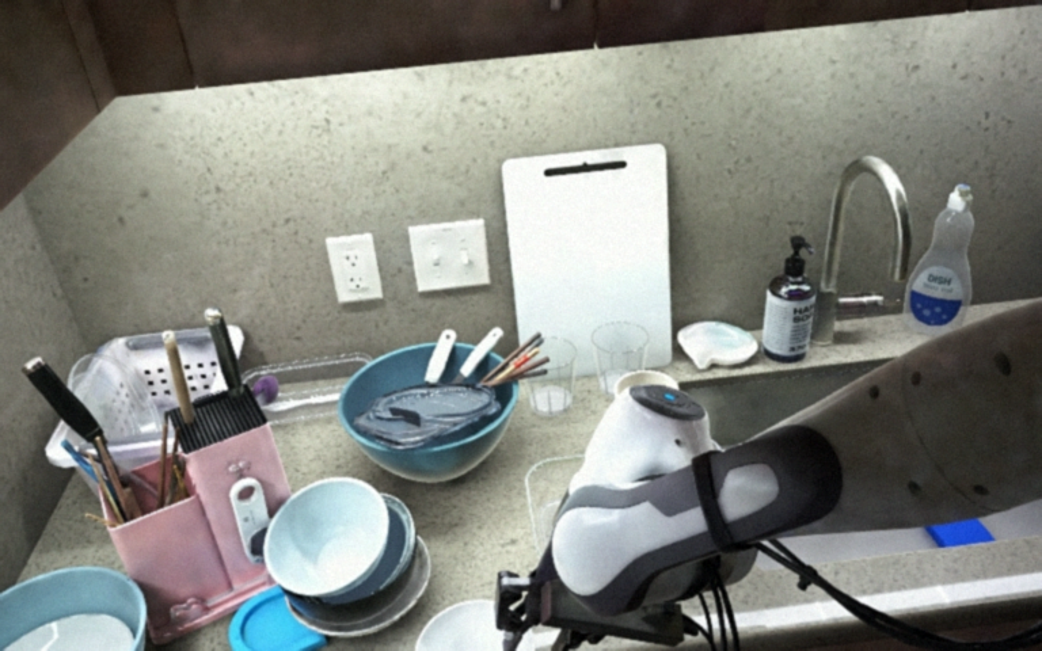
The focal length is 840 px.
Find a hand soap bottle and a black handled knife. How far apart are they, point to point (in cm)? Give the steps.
Hand soap bottle: pixel (790, 301), depth ~ 132.7 cm
Black handled knife: pixel (236, 383), depth ~ 99.0 cm
Difference in the image plane ~ 76.4 cm
Depth difference = 132.7 - 99.0 = 33.7 cm
Straight-line distance = sqrt(difference in the image plane**2 + depth difference**2) = sqrt(76.4**2 + 33.7**2) = 83.5 cm
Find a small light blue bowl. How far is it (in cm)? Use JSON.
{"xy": [327, 562], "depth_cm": 102.1}
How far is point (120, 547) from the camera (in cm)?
94.3
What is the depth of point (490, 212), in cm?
130.9
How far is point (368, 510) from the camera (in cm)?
103.8
